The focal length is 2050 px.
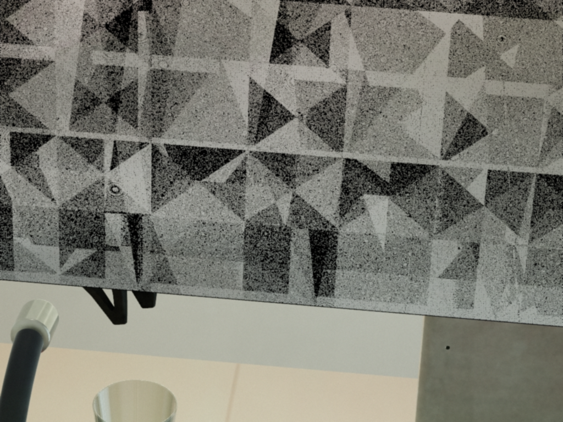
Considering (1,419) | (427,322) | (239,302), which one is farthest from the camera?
(239,302)

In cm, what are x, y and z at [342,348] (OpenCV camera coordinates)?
(10.5, 23.7, 351.7)

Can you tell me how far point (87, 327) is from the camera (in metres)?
3.546

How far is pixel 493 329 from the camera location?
6.319 ft

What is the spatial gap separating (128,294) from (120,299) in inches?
68.68

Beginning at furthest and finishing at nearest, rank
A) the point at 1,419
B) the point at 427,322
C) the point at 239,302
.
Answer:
the point at 239,302 → the point at 427,322 → the point at 1,419

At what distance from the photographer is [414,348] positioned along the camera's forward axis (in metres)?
3.502

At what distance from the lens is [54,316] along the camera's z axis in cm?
142.4

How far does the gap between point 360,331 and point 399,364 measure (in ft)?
0.312

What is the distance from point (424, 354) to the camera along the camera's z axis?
1.951 metres

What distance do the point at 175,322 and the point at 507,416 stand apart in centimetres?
159.8

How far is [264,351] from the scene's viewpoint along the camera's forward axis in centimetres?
353.6

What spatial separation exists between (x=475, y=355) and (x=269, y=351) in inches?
63.32

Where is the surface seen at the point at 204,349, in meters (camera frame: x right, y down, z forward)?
(-0.133, 0.241, 3.546)

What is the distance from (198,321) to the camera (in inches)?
138.47

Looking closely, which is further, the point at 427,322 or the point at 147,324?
the point at 147,324

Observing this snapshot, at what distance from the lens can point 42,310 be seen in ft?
4.649

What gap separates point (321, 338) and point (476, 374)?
1.562 metres

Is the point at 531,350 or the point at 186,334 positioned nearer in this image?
the point at 531,350

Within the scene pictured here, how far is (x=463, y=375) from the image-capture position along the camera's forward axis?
6.416 feet

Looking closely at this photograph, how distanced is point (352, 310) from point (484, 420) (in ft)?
4.914

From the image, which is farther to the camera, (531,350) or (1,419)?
(531,350)

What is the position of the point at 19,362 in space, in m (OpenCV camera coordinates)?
(-0.176, 0.102, 1.377)
